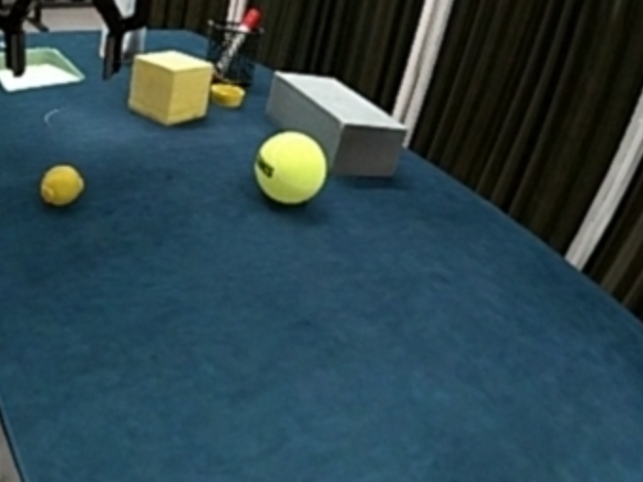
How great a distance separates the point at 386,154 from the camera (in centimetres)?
60.0

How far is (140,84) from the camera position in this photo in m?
0.578

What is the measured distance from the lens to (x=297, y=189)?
459 mm

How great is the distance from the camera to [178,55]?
0.608 m

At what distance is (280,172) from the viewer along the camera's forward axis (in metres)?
0.451

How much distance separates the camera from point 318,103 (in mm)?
585

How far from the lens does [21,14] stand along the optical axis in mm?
311

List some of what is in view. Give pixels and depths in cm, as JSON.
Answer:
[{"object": "black pen cup", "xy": [244, 84], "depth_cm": 78.7}, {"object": "yellow cube", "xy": [173, 84], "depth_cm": 55.5}, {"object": "yellow-green tennis ball", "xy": [299, 167], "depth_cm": 45.0}, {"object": "grey box", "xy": [309, 106], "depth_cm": 60.0}]

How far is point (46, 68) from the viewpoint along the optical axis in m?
0.674
